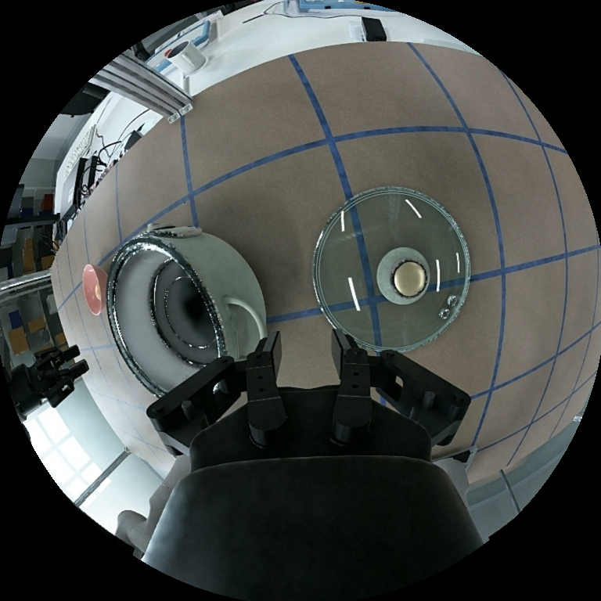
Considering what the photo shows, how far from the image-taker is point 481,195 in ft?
0.68

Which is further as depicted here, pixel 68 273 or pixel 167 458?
pixel 167 458

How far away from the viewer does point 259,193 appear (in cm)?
27.7

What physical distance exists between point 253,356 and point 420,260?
0.22m

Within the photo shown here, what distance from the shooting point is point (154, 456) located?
643 millimetres

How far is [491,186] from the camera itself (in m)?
0.20

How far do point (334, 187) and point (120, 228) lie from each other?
18.88 inches

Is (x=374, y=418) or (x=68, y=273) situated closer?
(x=374, y=418)

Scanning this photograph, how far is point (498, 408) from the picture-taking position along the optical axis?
0.28 meters

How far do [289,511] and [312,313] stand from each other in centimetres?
29.0

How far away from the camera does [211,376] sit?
0.09 m

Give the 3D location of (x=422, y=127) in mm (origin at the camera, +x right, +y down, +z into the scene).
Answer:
(184, -259, 201)

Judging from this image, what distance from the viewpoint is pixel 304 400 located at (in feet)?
0.25

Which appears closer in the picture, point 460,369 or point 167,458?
point 460,369

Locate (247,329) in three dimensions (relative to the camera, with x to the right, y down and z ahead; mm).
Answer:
(-61, 34, 235)

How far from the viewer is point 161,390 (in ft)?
0.83

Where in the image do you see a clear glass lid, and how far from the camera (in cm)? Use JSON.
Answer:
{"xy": [380, 268], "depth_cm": 24.0}

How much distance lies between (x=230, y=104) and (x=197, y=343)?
0.42 meters
